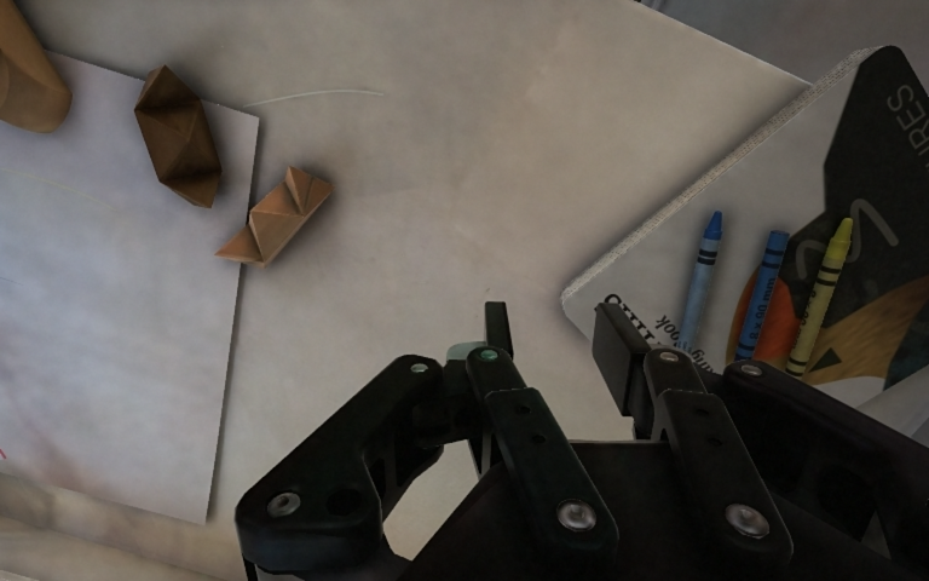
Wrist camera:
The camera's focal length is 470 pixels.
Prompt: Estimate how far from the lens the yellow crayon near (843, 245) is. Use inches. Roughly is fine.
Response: about 9 inches

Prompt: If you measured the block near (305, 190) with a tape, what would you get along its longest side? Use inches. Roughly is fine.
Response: about 2 inches

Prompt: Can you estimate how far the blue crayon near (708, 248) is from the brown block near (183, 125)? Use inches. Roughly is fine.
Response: about 10 inches

